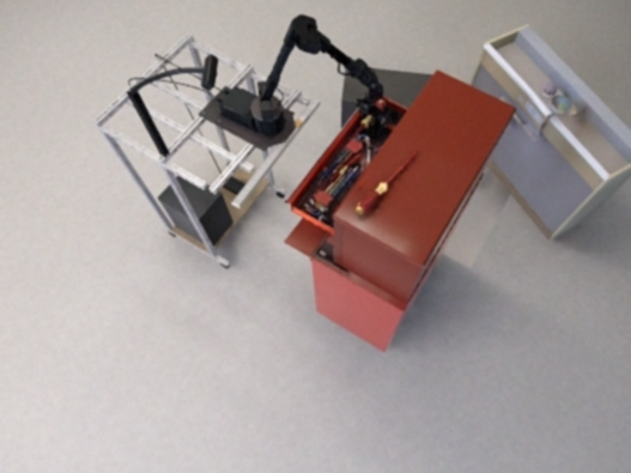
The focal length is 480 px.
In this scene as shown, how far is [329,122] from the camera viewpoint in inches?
102.55

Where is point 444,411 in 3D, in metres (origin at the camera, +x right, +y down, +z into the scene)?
(0.537, 0.727, 1.944)

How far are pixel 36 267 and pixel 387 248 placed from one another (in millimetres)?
1795

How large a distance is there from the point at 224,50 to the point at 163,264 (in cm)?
132.3

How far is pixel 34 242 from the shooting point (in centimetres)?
234.4

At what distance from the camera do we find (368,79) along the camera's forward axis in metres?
1.400

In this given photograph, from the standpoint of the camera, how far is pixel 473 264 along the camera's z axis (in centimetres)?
222.4

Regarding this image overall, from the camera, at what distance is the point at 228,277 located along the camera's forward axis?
2.237m

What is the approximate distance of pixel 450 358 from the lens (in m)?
2.036

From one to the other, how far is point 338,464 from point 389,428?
246 millimetres

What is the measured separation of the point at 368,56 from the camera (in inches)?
110.43

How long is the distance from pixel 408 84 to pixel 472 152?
896 mm

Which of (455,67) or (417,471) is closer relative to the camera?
(417,471)

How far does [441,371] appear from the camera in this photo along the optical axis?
201.4 cm

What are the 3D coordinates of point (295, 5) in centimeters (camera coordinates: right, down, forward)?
(-11.7, -140.3, 299.6)

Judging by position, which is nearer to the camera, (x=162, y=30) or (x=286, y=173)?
(x=286, y=173)

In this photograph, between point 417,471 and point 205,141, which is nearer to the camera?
point 205,141
